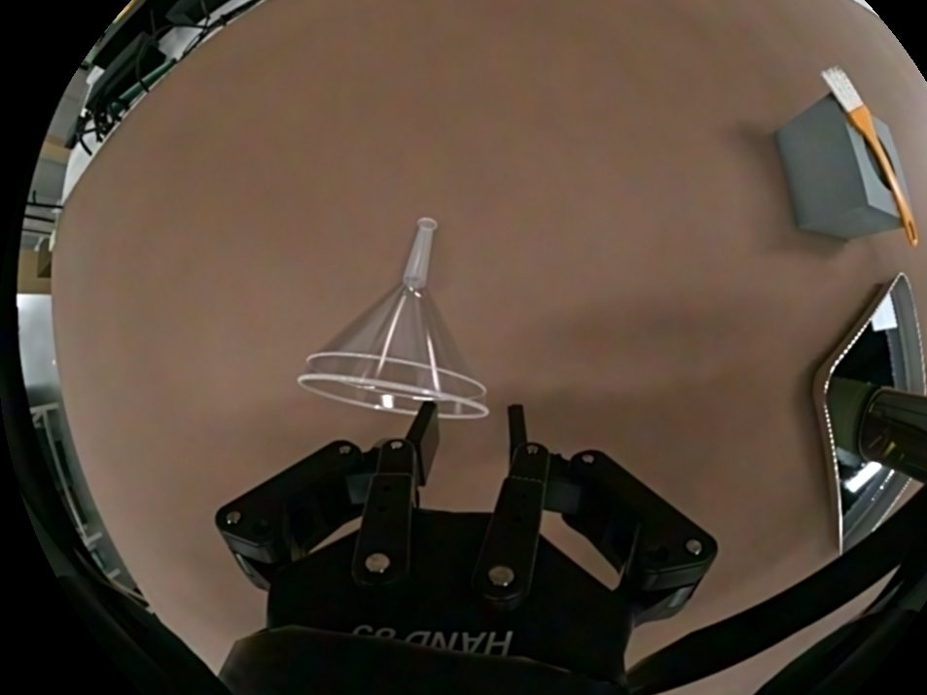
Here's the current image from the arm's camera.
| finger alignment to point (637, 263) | Right by 0.101 m, up by 0.074 m |
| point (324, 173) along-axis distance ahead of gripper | 0.088 m |
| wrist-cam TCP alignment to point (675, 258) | Right by 0.129 m, up by 0.080 m |
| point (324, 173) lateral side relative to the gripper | Left |
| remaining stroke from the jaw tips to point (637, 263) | 0.068 m |
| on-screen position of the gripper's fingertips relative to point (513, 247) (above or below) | Below |
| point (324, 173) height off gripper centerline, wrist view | Up by 0.144 m |
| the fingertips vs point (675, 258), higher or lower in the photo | Lower |
